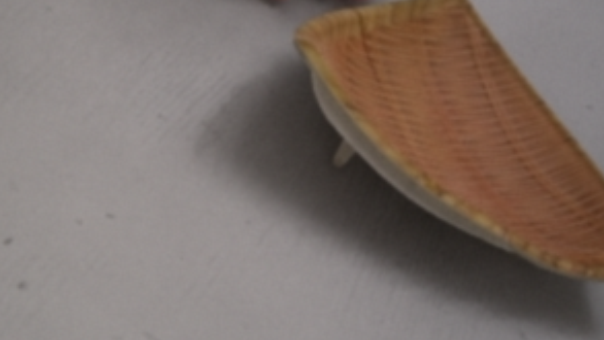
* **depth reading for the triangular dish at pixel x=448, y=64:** 71.3cm
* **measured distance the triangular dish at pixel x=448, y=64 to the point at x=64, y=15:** 23.1cm
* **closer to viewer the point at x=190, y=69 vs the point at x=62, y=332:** the point at x=62, y=332
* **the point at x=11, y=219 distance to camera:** 48.3cm
